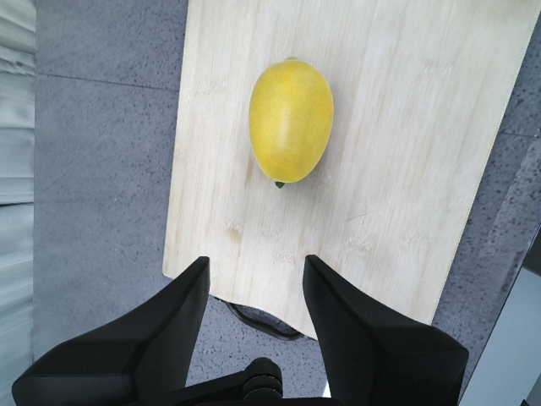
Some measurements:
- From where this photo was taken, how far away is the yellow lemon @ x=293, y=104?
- about 5.1 in
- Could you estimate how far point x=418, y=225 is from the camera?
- about 6.6 in
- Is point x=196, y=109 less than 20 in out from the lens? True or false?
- true
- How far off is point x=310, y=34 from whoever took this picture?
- about 7.1 in
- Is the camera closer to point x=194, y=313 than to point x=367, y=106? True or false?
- true
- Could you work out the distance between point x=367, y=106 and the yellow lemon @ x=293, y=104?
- about 3.1 in
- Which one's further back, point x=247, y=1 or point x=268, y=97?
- point x=247, y=1
